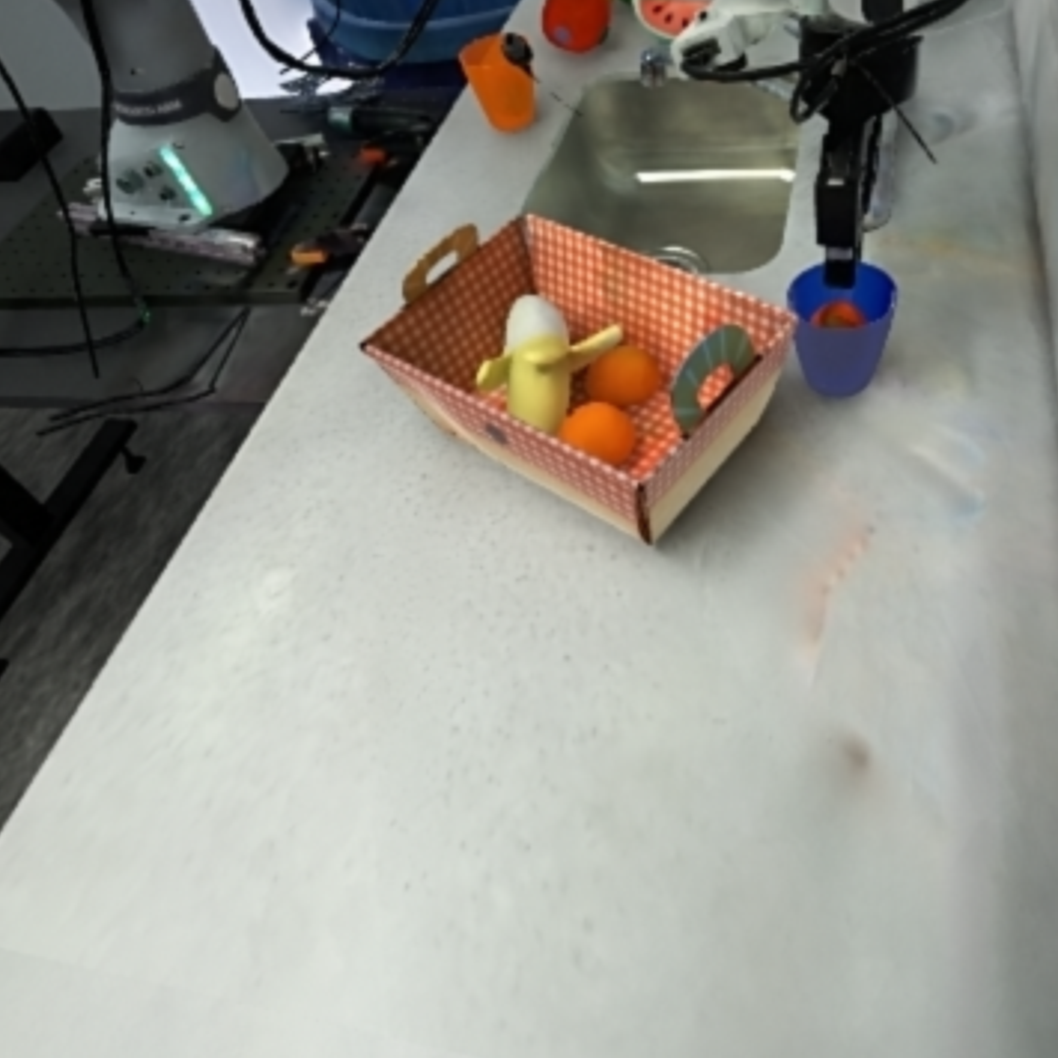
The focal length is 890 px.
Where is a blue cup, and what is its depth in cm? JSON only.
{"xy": [832, 353], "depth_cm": 62.1}
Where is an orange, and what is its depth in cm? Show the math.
Location: (636, 379)
Opposite edges: (587, 377), (660, 377)
Size in pixels = 660 - 587 = 73 px
Actual size ~ 5.5 cm
Distance = focal length * actual size / size in pixels = 890 * 5.5 / 73 = 67.1 cm
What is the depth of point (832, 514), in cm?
60.3
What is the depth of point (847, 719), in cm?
51.0
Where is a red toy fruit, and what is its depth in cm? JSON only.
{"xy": [579, 31], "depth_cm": 106.1}
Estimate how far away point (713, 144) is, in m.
1.106
